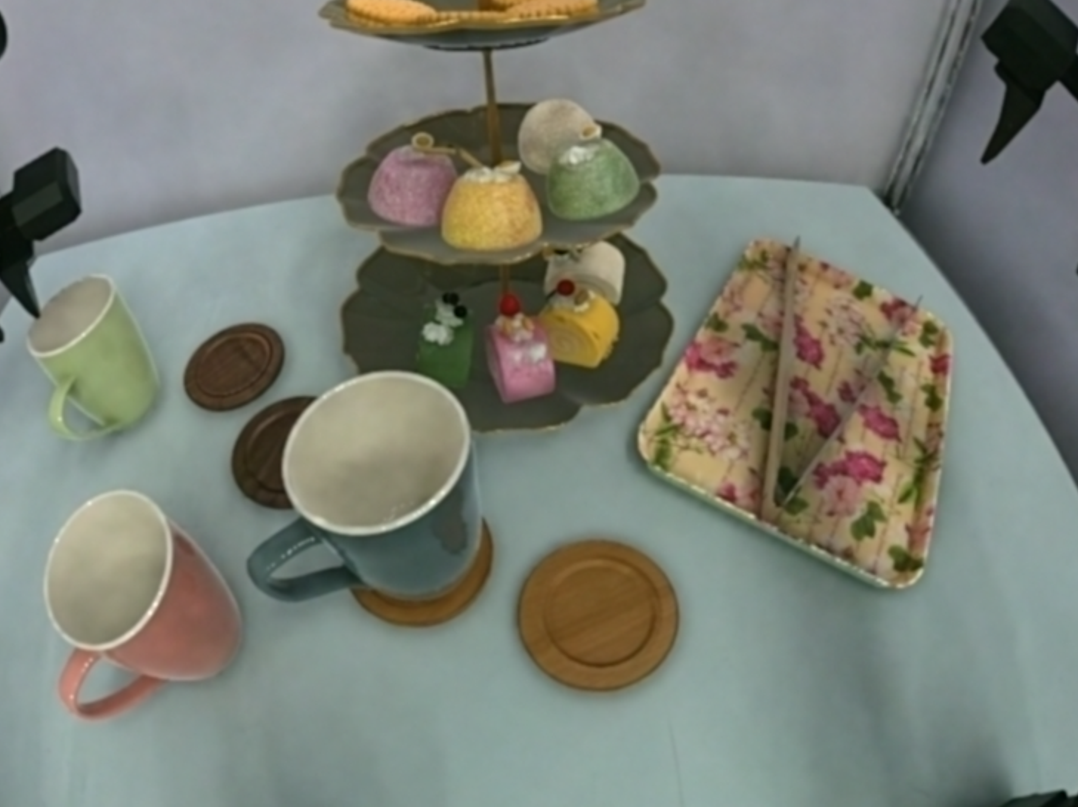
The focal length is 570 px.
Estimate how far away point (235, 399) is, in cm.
38.8
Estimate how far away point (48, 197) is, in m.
0.226
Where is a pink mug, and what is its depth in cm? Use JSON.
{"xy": [117, 562], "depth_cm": 25.2}
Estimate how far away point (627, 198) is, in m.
0.315
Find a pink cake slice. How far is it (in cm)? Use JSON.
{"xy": [504, 340], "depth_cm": 36.6}
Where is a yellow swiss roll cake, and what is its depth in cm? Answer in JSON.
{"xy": [570, 333], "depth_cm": 39.1}
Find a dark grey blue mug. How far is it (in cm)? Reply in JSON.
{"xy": [398, 445], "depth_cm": 29.9}
